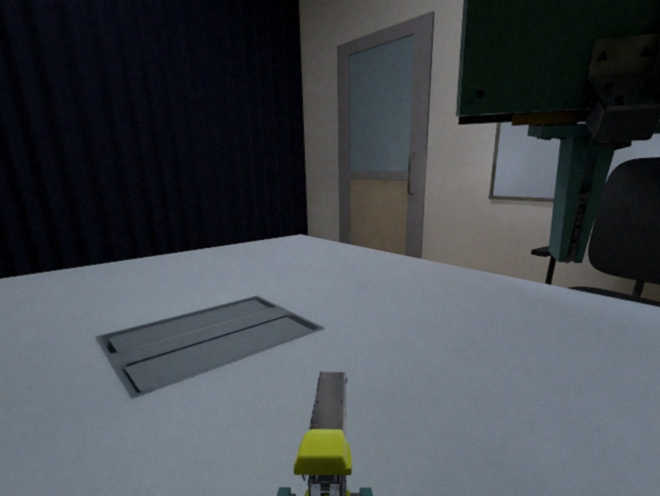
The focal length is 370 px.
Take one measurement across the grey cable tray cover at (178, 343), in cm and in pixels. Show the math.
Physical span: about 39.3 cm
Endpoints: (112, 368), (281, 306)
Span in the image = sqrt((281 - 112)^2 + (368 - 306)^2) = 180 px
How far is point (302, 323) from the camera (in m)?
0.885
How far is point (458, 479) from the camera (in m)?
0.425
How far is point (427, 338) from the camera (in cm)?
77.8
